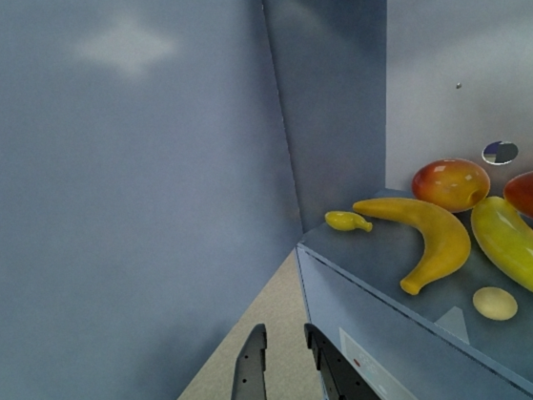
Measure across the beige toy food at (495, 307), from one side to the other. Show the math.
Real size ≈ 2.2 cm
Opposite edges: (495, 287), (495, 319)
Size in pixels = 319 - 287 = 32 px
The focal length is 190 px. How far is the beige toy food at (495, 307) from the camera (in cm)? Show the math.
Distance from the camera = focal length · real size / size in pixels = 190 · 2.2 / 32 = 13.1 cm
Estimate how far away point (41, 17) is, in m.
0.080
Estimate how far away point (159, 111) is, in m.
0.119
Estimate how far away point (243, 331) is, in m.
1.471
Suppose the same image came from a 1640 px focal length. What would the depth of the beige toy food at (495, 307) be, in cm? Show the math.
Distance from the camera = focal length · real size / size in pixels = 1640 · 2.2 / 32 = 112.8 cm
